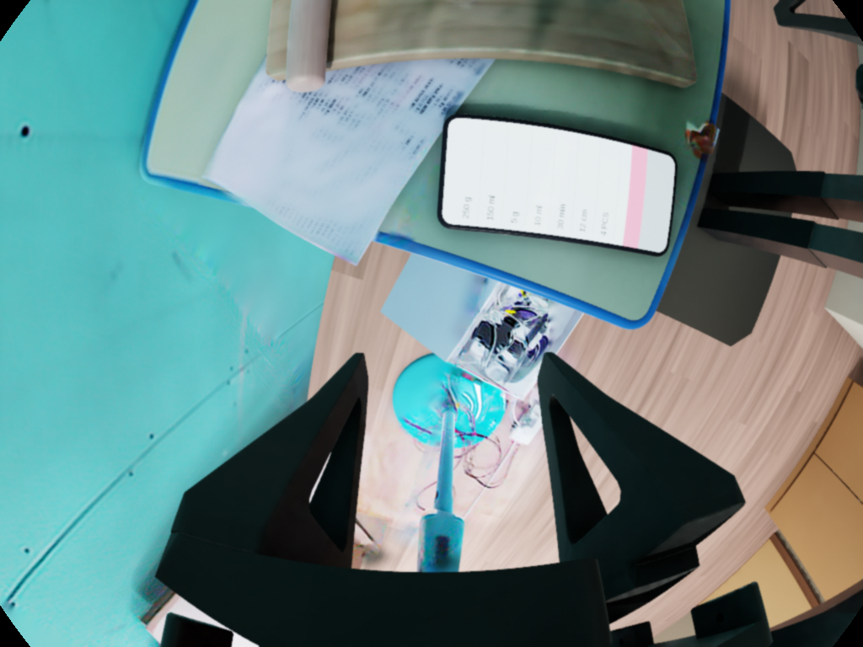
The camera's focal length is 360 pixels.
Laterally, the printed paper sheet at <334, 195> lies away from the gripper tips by 74 mm left.
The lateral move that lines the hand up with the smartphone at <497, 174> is 33 mm right.
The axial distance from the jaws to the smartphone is 132 mm.
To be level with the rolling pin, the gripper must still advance 139 mm.
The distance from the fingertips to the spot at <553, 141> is 163 mm.
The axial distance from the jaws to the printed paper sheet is 144 mm.
